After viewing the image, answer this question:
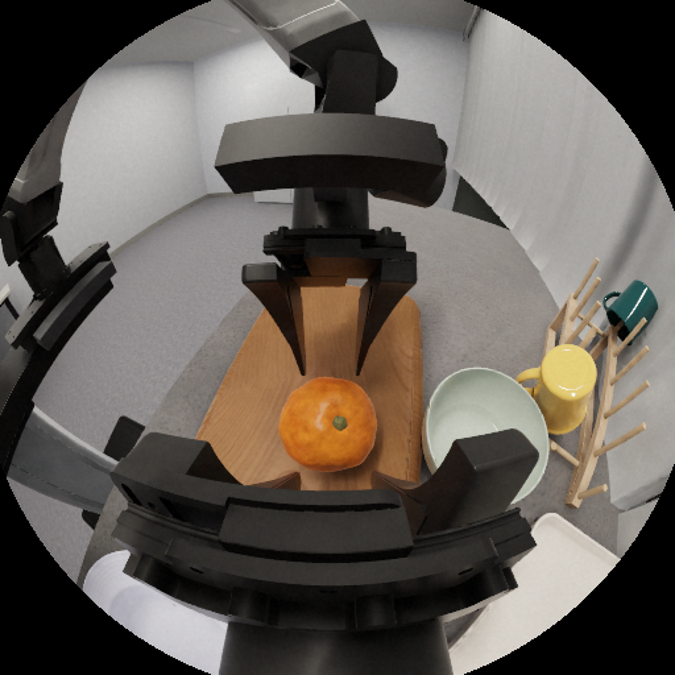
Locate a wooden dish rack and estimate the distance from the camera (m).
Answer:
[588,454], 0.167 m

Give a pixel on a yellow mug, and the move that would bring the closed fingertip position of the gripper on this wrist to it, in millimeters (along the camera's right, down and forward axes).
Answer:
(555,381), offset (198, -49, 19)

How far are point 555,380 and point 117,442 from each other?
122.1cm

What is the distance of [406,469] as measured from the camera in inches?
7.57

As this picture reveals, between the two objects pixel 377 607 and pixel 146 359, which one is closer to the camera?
pixel 377 607

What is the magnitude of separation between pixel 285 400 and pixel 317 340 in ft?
0.277

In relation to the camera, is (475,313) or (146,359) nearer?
(475,313)

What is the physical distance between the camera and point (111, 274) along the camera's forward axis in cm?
22.0

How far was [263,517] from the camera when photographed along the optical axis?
0.101ft

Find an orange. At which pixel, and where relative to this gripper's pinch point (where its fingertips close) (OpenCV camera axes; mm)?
(342,417), offset (4, -39, 10)

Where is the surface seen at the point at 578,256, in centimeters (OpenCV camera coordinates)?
(54.1, -18.2, 34.7)

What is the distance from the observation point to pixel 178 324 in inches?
56.62

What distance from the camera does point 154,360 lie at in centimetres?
123.0

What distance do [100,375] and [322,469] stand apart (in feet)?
6.068

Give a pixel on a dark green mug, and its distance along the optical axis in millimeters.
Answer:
(616, 317), 233 millimeters

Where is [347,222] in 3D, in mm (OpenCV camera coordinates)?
(6, -73, 144)

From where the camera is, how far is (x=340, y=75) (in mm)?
92

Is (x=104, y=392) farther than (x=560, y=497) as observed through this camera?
Yes

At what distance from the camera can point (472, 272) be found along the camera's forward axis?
458 mm

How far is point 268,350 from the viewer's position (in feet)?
0.919

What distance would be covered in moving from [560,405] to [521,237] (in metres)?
0.743
